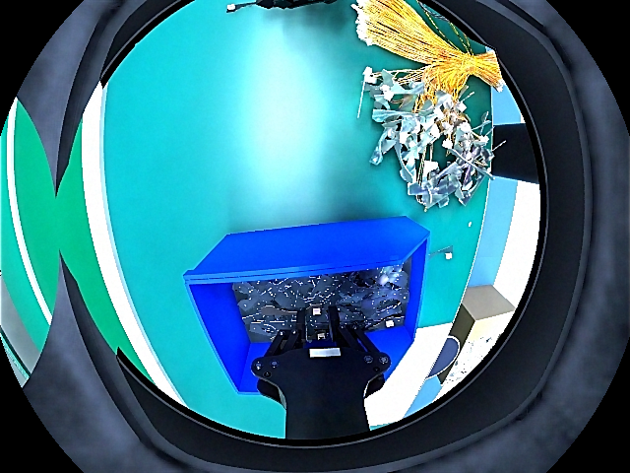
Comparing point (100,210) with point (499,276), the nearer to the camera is point (100,210).
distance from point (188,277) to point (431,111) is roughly 8.4 inches
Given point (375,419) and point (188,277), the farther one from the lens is point (375,419).
